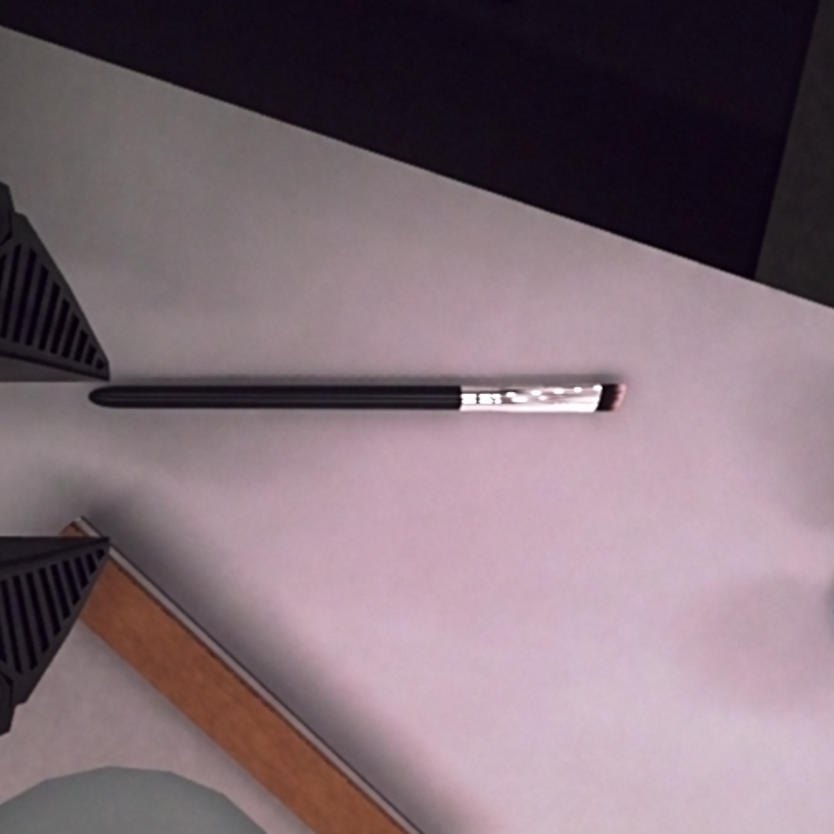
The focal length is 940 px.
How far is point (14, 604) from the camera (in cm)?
16.1
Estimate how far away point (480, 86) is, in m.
0.61
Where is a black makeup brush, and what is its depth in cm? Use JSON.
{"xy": [515, 401], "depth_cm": 26.8}
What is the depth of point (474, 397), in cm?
26.5
